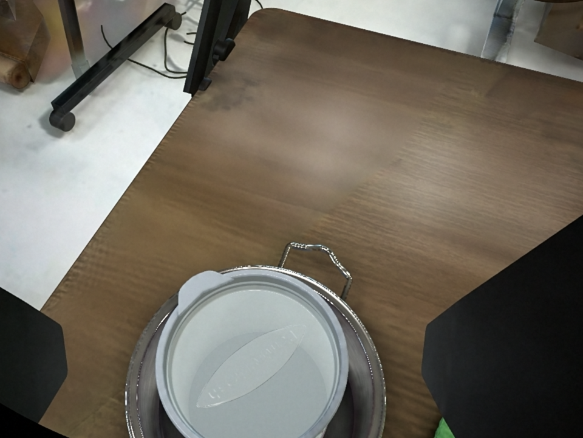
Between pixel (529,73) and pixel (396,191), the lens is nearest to pixel (396,191).
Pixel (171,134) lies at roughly 30.6 centimeters from the camera.
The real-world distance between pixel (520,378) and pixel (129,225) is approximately 22.9 centimeters.
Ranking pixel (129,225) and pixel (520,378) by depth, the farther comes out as pixel (129,225).
